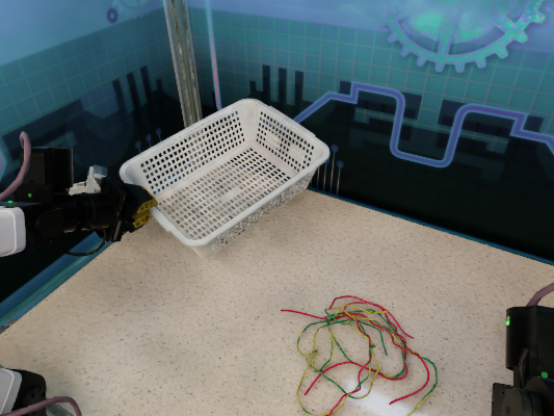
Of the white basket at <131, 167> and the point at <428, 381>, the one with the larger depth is the white basket at <131, 167>.
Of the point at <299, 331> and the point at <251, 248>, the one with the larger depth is the point at <251, 248>.
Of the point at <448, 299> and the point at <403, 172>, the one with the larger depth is the point at <403, 172>.
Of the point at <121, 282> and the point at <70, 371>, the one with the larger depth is the point at <121, 282>.
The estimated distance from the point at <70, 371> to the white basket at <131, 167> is 0.377 m.
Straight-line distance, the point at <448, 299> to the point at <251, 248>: 0.411 m.
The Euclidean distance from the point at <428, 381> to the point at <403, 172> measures 0.456 m.
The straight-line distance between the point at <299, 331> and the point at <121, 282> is 0.378 m.
